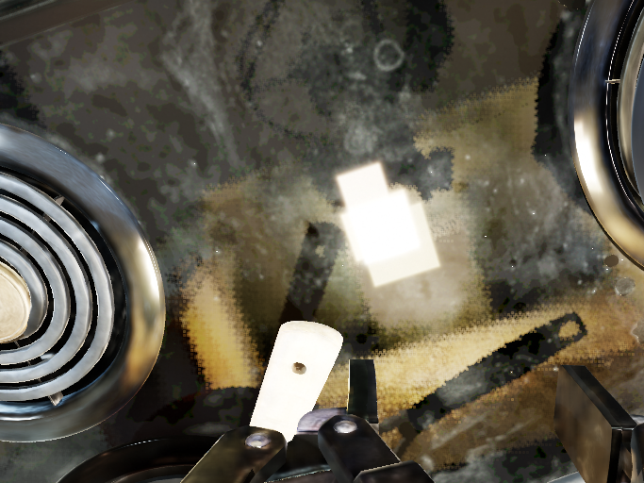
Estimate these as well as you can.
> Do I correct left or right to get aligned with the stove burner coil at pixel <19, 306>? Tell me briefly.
Left, that's it.
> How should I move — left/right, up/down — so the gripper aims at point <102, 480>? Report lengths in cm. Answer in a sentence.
I'd say 19.5 cm to the left and 13.9 cm down.
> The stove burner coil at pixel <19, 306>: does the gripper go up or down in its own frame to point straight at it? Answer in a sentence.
To aim directly at the stove burner coil at pixel <19, 306>, the end effector must shift, in its own frame, down.
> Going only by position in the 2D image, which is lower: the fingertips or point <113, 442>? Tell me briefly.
In the 2D image, point <113, 442> appears lower than the fingertips.
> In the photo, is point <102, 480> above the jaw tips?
No.
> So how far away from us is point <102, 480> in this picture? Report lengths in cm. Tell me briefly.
Approximately 35.4 cm.
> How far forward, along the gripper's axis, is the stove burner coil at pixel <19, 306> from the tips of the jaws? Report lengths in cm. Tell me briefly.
13.4 cm more.
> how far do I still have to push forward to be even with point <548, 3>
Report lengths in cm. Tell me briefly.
Still 13.8 cm.
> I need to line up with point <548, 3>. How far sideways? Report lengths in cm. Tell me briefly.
Roughly 6.1 cm to the right.
